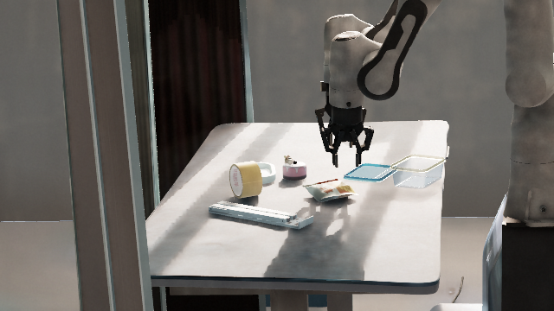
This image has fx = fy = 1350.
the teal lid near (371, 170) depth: 3.65 m
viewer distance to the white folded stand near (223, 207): 3.32 m
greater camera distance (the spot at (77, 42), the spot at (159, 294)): the spot at (159, 294)
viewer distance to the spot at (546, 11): 3.06 m
